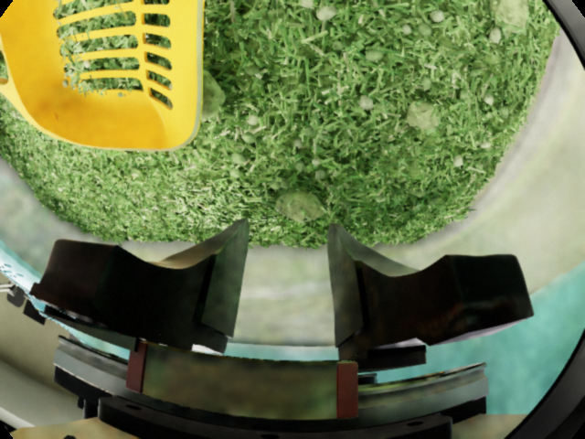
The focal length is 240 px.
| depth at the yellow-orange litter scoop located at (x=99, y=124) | 8.6 cm |
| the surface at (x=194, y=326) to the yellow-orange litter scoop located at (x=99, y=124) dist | 10.3 cm |
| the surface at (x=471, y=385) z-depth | 2.6 cm |
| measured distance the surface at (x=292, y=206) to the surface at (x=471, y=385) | 11.4 cm |
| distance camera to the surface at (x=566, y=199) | 6.9 cm |
